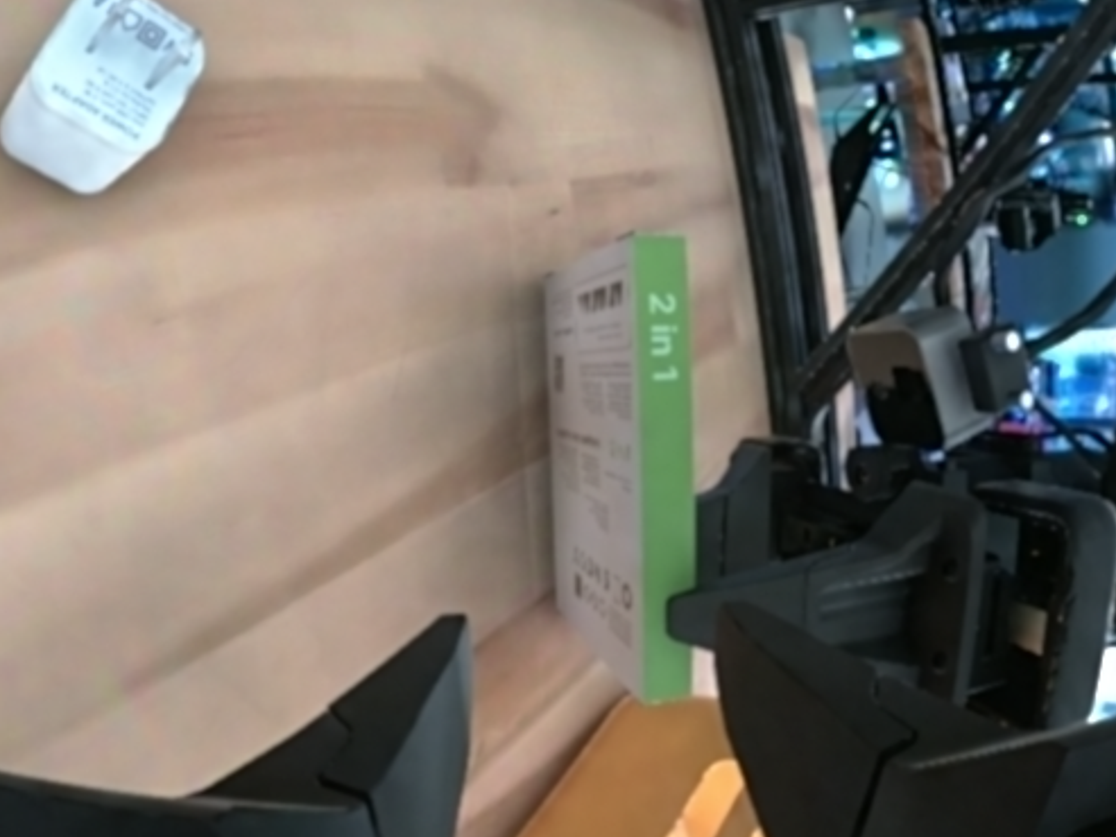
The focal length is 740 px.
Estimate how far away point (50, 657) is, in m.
0.119
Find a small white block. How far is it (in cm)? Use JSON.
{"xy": [155, 57], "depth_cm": 10.3}
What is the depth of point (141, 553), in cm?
13.7
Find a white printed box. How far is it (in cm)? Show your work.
Position in the image: (596, 356)
Endpoints: (614, 242), (632, 696)
Size in the image = sqrt((632 - 614)**2 + (696 - 242)**2) = 454 px
Physical size ~ 11.3 cm
Depth = focal length * physical size / size in the image = 740 * 11.3 / 454 = 18.4 cm
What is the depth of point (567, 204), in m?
0.249
